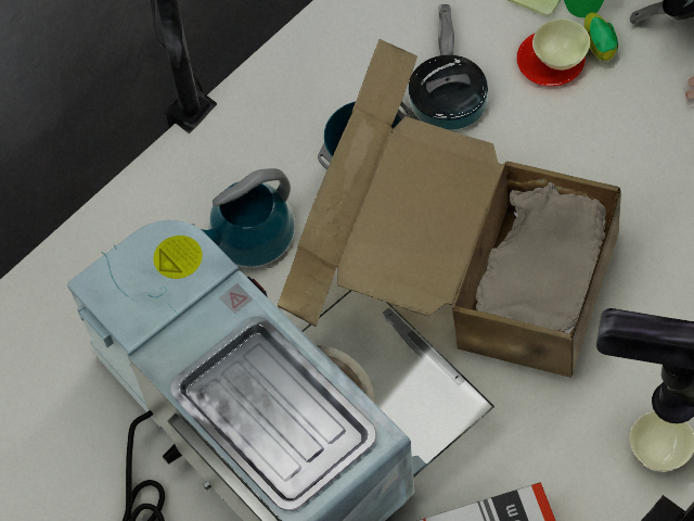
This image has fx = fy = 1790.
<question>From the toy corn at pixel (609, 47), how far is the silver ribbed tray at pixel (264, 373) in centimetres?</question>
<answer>76 cm</answer>
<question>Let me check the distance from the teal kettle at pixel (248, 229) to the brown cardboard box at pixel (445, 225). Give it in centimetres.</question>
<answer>27 cm</answer>
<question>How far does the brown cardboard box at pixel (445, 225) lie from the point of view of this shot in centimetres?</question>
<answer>235 cm</answer>
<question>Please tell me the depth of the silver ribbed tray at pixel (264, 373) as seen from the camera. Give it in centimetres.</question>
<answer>216 cm</answer>
